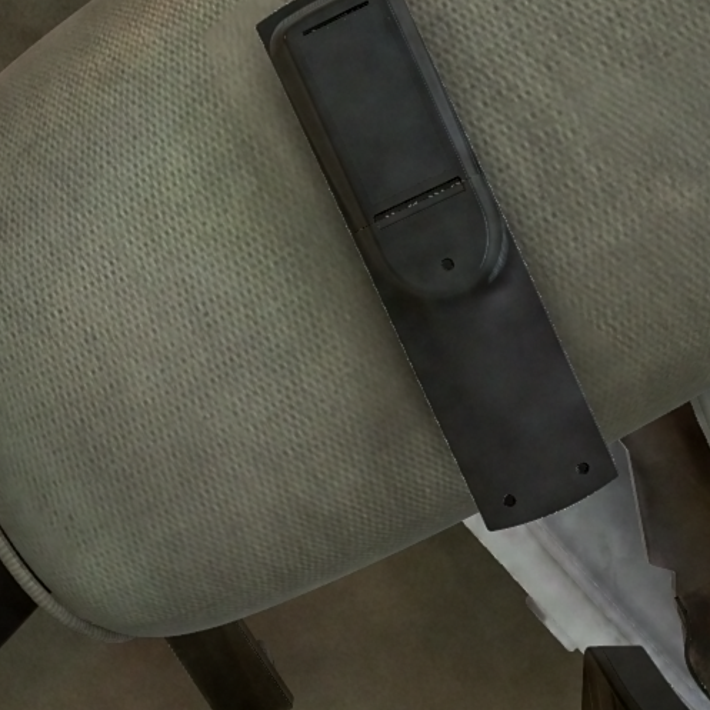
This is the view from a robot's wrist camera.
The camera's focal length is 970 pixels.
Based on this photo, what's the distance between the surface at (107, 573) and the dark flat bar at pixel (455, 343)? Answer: 162 mm.
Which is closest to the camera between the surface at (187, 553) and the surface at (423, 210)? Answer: The surface at (423, 210).
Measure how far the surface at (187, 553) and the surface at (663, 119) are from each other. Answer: 233 mm.
